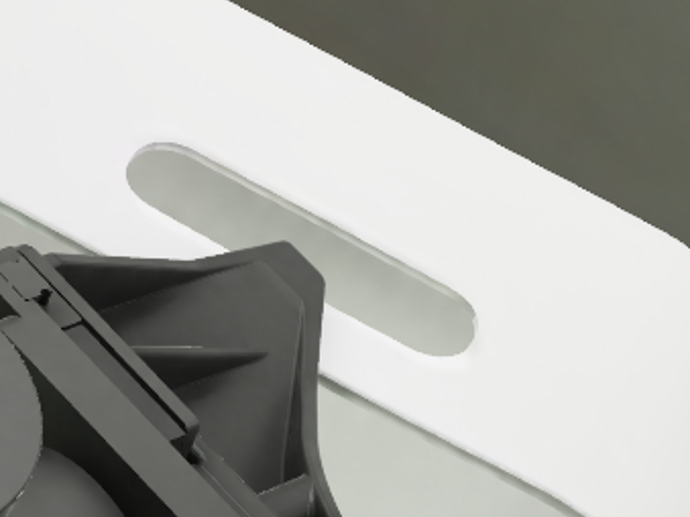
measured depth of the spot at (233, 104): 923 mm
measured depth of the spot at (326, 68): 941 mm
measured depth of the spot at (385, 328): 990 mm
